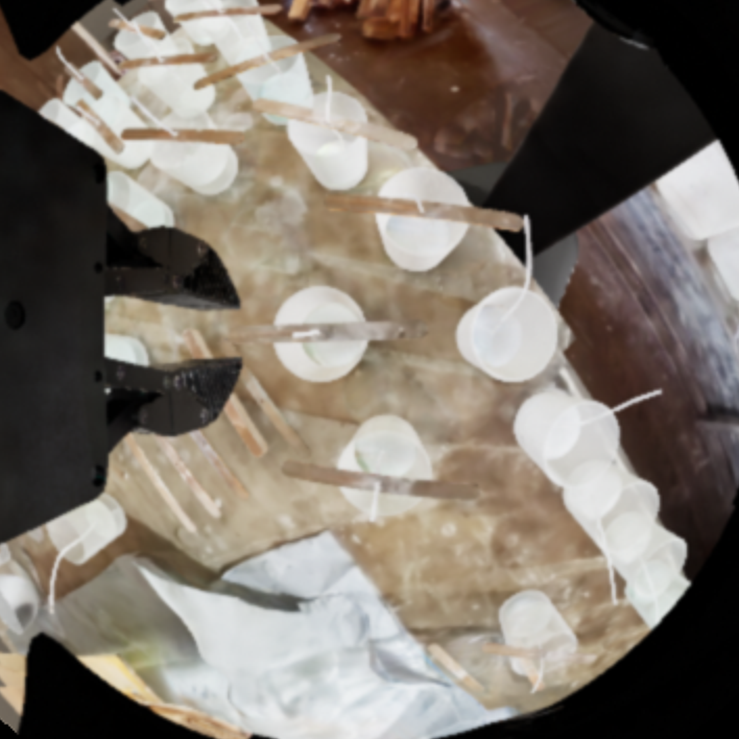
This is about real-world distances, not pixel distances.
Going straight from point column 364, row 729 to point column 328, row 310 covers 15 inches.
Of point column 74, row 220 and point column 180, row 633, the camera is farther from point column 180, row 633.
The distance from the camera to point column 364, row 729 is 9 inches.
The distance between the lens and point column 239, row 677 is 8 inches.
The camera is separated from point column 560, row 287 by 34 inches.
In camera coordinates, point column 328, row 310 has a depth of 10 inches.
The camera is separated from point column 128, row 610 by 12 inches.
